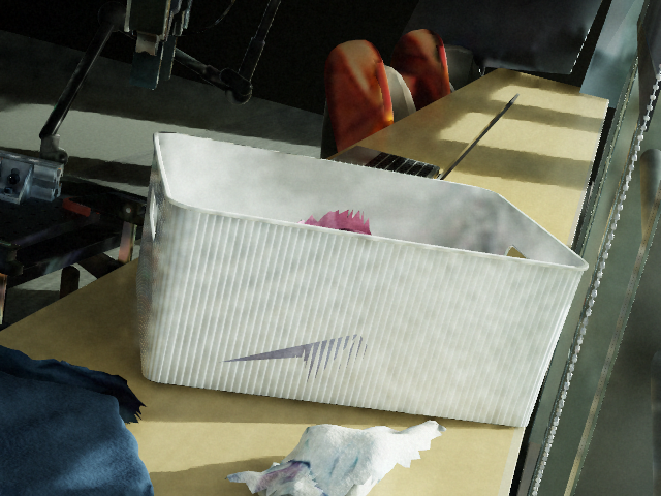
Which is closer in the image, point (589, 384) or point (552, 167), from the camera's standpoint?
point (589, 384)

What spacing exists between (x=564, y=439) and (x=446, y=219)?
733 mm

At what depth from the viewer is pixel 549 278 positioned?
3.294 ft

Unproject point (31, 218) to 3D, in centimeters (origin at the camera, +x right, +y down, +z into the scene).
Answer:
(-32.6, -3.2, 125.1)

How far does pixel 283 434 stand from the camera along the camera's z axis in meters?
0.93

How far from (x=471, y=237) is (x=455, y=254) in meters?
0.31

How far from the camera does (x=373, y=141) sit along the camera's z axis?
7.718ft

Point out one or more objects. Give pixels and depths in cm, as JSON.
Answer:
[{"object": "white plastic laundry basket", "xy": [248, 276], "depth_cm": 95.0}, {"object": "white cloth", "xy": [367, 457], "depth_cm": 81.3}]

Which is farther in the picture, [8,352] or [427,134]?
[427,134]

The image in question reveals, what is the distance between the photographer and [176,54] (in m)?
1.59

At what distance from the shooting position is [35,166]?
131.9 centimetres

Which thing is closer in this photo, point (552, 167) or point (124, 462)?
point (124, 462)

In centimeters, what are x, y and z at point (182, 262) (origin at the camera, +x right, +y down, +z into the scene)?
(-12.1, 1.2, 93.6)

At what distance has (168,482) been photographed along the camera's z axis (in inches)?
32.11

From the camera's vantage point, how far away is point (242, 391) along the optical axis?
0.99 meters

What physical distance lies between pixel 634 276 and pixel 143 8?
1.356 ft

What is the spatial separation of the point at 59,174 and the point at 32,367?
1.755ft

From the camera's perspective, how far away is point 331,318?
3.210ft
